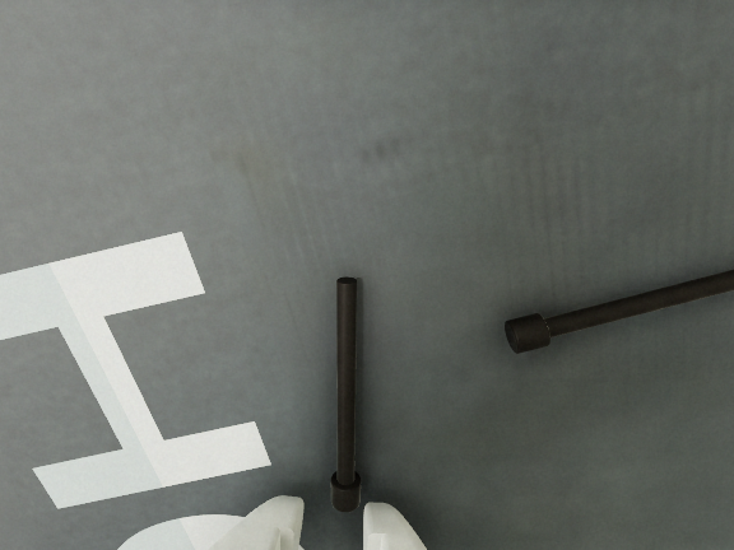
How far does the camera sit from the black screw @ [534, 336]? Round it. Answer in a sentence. The camera sees the black screw @ [534, 336] at a depth of 7 cm.
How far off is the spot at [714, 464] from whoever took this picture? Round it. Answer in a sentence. From the viewpoint of this photo, the spot at [714, 464] is 8 cm away.
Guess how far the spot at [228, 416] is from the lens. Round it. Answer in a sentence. Along the camera's viewing axis, the spot at [228, 416] is 7 cm out.
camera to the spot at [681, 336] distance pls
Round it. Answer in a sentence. Along the camera's viewing axis, the spot at [681, 336] is 7 cm out.
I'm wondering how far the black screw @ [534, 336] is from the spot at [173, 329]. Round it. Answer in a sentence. Taking depth into account, the spot at [173, 329] and the black screw @ [534, 336] are 5 cm apart.
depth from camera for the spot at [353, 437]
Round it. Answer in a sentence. From where the picture was taken, the spot at [353, 437] is about 7 cm away.
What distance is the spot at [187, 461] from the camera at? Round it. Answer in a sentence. The z-distance from the camera to the spot at [187, 461] is 8 cm.
